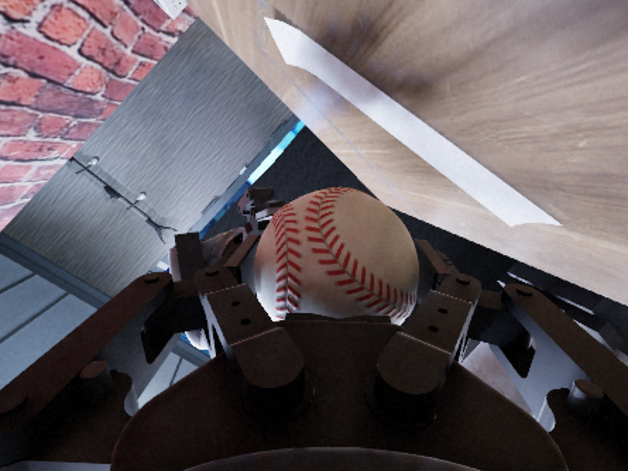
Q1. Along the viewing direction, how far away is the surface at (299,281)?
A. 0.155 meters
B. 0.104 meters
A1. B

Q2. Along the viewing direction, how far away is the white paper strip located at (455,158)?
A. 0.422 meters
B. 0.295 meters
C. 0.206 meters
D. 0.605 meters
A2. B

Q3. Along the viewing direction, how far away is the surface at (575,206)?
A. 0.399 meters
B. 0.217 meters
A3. B

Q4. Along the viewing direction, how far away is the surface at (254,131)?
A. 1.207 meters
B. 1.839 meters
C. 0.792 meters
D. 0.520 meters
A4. B

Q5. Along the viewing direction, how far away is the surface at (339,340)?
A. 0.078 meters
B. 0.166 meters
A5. A

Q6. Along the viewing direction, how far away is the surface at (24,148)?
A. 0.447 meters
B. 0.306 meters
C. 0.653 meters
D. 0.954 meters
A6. C

